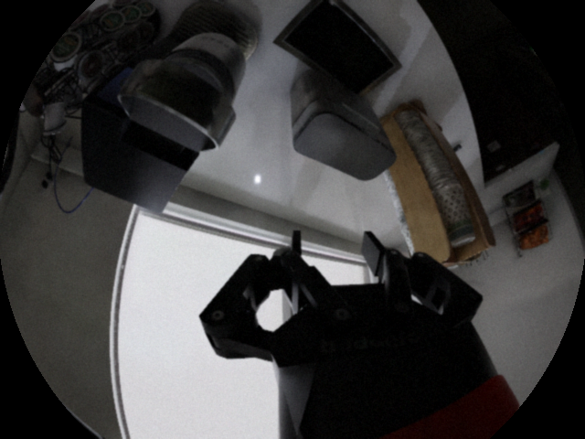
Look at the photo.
nearest pick (the point at (456, 198), the point at (101, 193)): the point at (456, 198)
the silver bin near (330, 137) observed depth: 0.37 m
camera depth of the point at (93, 198): 0.53 m
the point at (174, 117) depth value: 0.19 m
